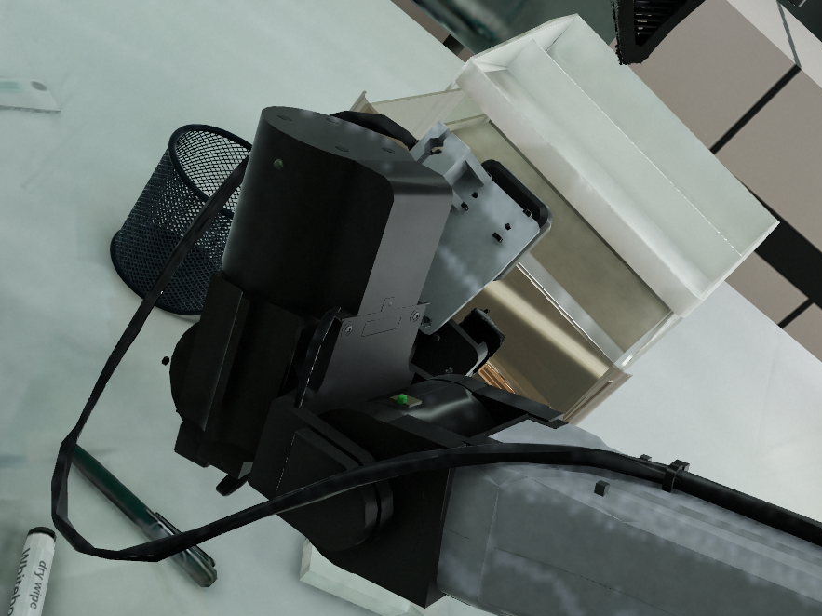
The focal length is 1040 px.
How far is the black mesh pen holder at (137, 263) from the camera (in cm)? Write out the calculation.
Actual span ≈ 11.4 cm
Edge pixels: (116, 272), (221, 129)
Apparent span = √((221 − 116)² + (272 − 129)²) = 177 px
Distance = focal length × actual span / apparent span = 1040 × 11.4 / 177 = 67.0 cm
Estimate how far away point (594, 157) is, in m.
0.754
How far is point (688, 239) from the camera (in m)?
0.743
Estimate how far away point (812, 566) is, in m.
0.293
